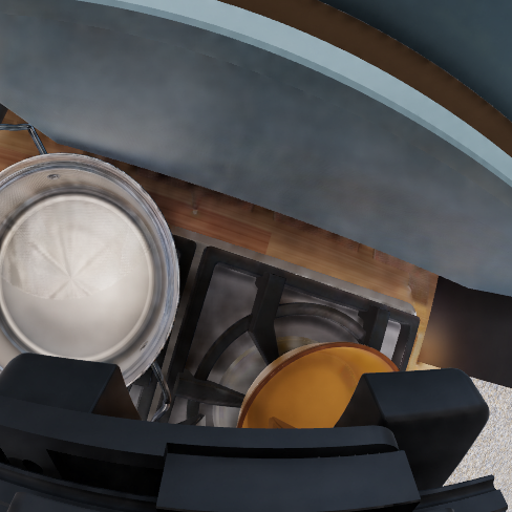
Which is the shorter reach from the fingertips, the spot at (x=128, y=271) or the silver metal pan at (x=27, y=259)?
spot at (x=128, y=271)

